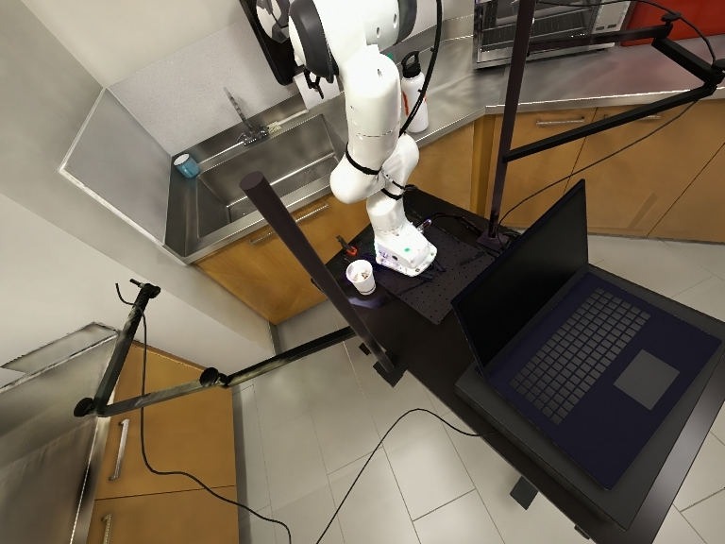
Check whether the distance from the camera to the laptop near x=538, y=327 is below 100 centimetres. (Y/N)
Y
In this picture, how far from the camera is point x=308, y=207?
129.4 centimetres
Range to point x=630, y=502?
50.6 centimetres
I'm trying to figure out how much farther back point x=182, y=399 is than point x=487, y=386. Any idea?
58.5 centimetres
